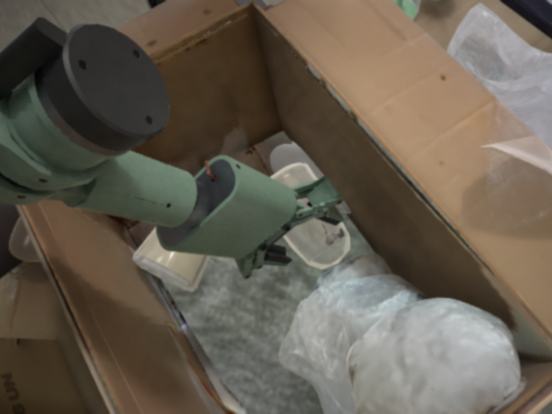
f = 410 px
### Between the surface at (365, 212) and the surface at (167, 240), which is nearer the lens? Return JSON.
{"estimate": "surface at (167, 240)"}

### Camera-to-surface at (5, 93) range, in inches? Return JSON.
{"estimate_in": 7.3}

### How far away does the surface at (276, 68) sit from the point where this was shot, in inches? Return JSON.
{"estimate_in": 17.6}

### In the actual world, the surface at (365, 212) is how far from the surface at (244, 297), in inches? Return JSON.
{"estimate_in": 7.7}

### How far away from the viewer does the surface at (244, 297) sit, in inches? Return JSON.
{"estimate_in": 21.4}

### Compare the depth of the surface at (132, 47) and the surface at (114, 13). Which is farther? Return JSON.
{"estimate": "surface at (114, 13)"}

### How far is the surface at (5, 93) away from the surface at (132, 47), in inches? Return JSON.
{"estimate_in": 2.3}

